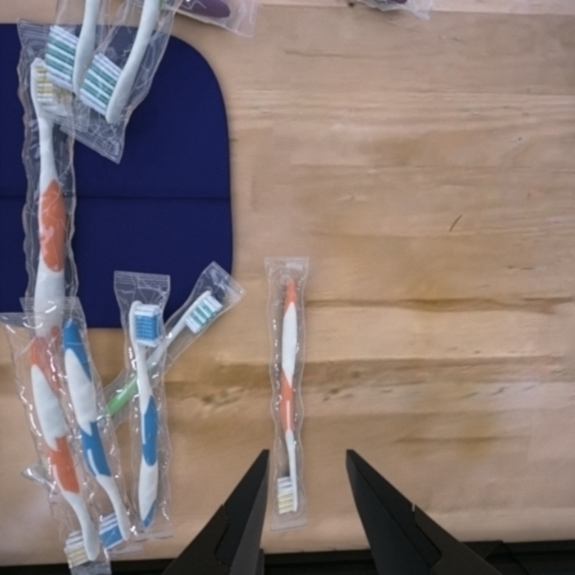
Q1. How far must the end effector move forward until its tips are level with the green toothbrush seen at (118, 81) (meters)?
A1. 0.023 meters

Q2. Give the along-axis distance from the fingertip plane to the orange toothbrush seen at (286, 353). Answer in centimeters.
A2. 3.7 centimeters

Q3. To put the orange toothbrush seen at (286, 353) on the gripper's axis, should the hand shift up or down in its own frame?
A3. up

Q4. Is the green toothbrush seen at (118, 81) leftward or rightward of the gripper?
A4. left

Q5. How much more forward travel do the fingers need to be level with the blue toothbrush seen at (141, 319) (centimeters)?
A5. 1.9 centimeters

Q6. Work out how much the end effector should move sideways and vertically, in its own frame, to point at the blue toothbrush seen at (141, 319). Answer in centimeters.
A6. left 9.3 centimeters; up 6.4 centimeters

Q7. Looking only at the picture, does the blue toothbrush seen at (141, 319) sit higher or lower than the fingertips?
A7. higher

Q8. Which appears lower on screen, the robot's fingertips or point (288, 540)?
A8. point (288, 540)

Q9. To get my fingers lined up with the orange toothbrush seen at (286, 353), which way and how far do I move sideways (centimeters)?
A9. left 1.1 centimeters

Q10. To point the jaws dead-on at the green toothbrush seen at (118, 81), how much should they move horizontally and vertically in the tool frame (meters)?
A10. left 0.099 meters; up 0.190 meters

